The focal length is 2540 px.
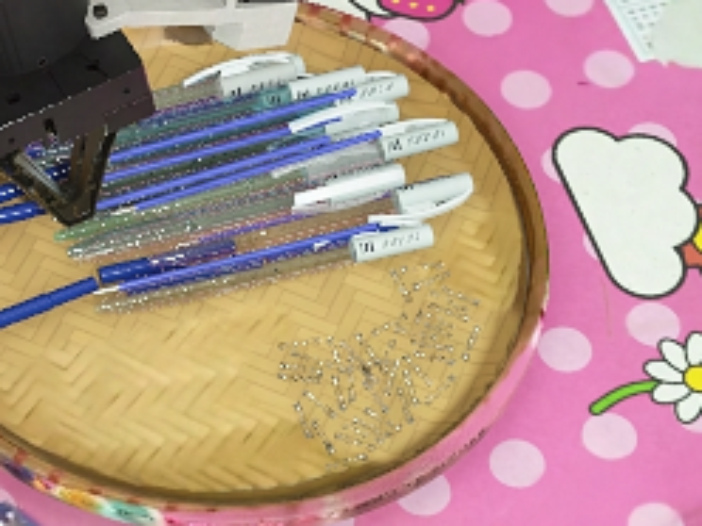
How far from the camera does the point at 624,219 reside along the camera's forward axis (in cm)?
107.3

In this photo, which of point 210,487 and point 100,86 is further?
point 210,487

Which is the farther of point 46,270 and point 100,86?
point 46,270

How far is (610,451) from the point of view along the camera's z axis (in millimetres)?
1003

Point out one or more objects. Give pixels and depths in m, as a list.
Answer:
- clear pen barrel (312, 193): 1.040 m

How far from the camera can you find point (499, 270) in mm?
1047

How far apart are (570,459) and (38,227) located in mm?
237

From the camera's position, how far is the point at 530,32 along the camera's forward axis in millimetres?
1132

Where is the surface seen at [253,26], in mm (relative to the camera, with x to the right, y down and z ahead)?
(-37, -90, 966)

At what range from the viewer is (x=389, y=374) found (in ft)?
3.324

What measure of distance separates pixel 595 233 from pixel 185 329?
0.592ft

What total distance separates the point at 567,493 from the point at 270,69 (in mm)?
228

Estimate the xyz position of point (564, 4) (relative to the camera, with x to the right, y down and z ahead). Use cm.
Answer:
(9.6, -11.7, 114.4)

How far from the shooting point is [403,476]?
0.967 metres

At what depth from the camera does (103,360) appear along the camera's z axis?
1007 millimetres

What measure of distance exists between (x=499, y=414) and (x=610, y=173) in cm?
14.6

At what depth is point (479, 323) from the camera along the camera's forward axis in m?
1.031

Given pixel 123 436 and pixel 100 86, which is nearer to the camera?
pixel 100 86
